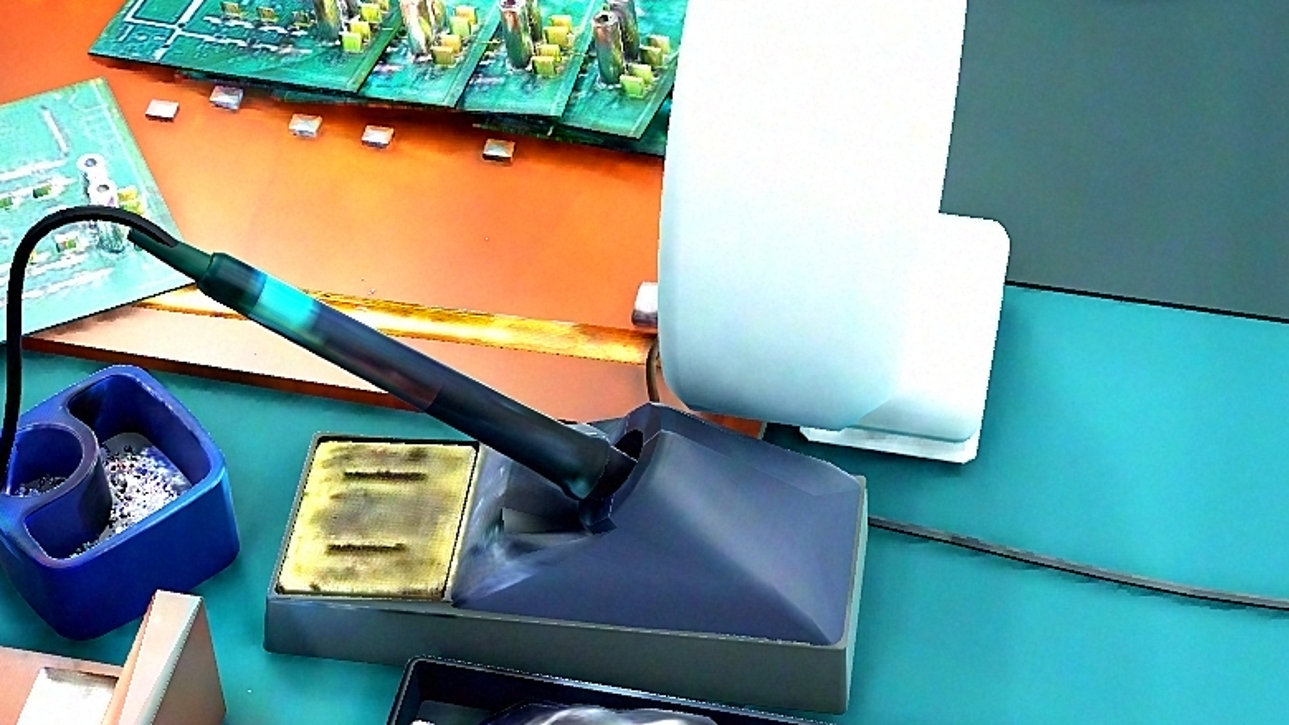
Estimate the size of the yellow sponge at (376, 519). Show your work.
True size ≈ 5.8 cm
Edges: (295, 517), (460, 523)
Size in the image = √((460 - 295)² + (523 - 517)²) = 165 px
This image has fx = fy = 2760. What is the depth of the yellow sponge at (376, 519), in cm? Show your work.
Distance = focal length × true size / size in the image = 2760 × 5.8 / 165 = 97.0 cm
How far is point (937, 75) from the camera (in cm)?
86.1
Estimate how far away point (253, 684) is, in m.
0.934
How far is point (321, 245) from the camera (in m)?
1.058
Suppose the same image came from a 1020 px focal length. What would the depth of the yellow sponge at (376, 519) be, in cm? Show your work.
Distance = focal length × true size / size in the image = 1020 × 5.8 / 165 = 35.9 cm
